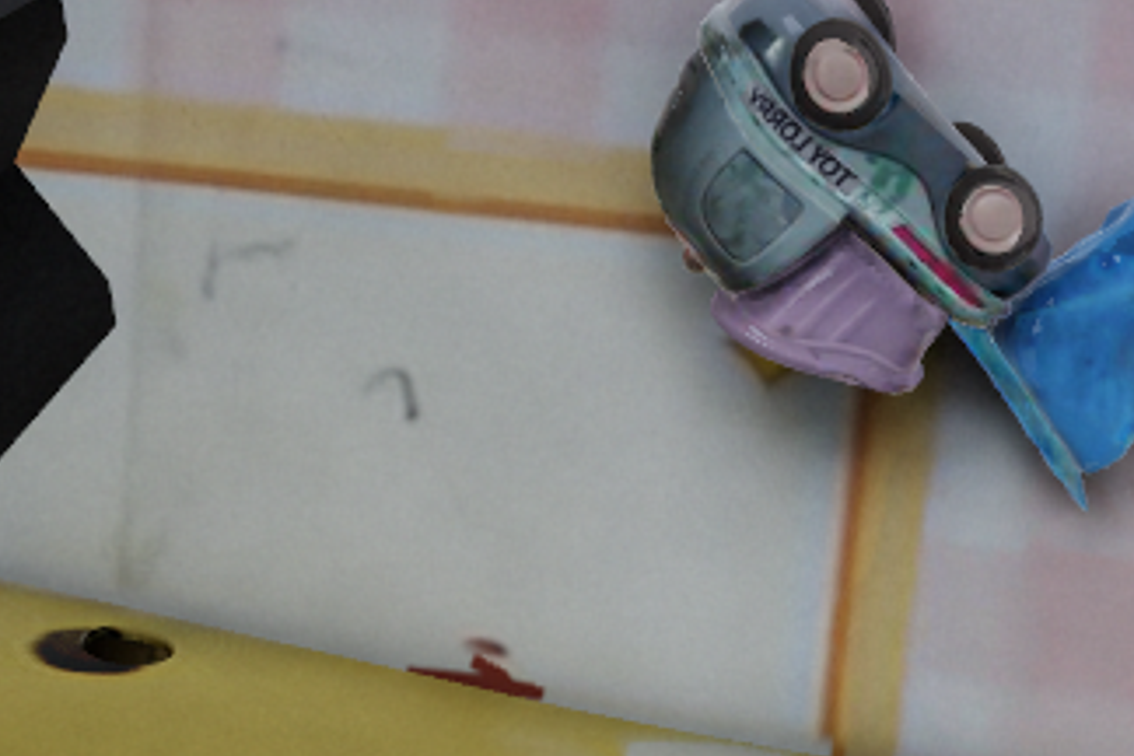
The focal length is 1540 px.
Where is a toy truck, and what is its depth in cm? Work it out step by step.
Position in the image: (768, 106)
Edges: (700, 33), (937, 333)
Apparent size = √((937 − 700)² + (333 − 33)²) = 382 px
Physical size ≈ 5.4 cm
Depth = focal length × physical size ÷ apparent size = 1540 × 5.4 ÷ 382 = 21.8 cm
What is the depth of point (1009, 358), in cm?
23.9
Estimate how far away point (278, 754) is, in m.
0.23
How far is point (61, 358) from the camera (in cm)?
8.9
